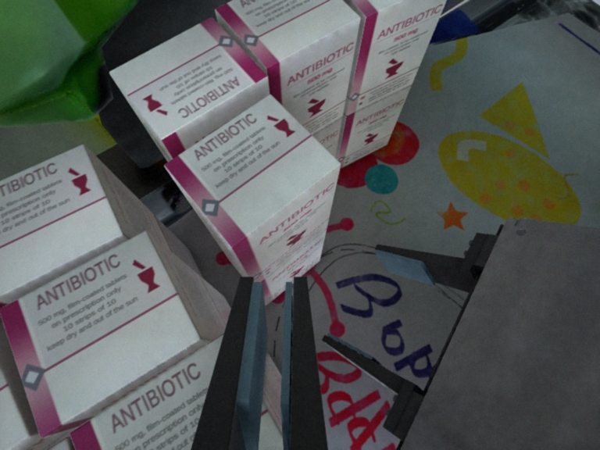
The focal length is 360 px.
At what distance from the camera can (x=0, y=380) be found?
5.65 inches

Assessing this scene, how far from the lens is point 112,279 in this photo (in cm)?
15.8

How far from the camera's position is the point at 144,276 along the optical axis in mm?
159

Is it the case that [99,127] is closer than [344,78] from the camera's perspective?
No

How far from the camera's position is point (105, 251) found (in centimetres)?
17.0

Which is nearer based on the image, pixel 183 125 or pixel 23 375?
pixel 23 375

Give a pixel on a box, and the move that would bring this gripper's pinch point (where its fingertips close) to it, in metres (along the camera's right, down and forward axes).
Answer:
[378,118], offset (0.082, -0.129, 0.216)

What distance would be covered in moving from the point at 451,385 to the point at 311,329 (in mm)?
119

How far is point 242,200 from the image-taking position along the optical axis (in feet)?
0.565

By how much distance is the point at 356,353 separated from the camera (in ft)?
0.727

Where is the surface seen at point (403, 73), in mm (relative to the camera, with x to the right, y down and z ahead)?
(85, -123, 292)

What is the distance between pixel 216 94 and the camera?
19.4 cm

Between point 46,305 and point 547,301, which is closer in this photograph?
point 46,305

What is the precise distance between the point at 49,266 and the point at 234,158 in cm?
9.7

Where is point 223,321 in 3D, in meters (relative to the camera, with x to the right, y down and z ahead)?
(-0.052, 0.066, 0.244)

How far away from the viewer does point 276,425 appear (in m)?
0.139

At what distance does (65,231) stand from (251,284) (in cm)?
11.1

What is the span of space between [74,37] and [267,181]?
17.6 centimetres
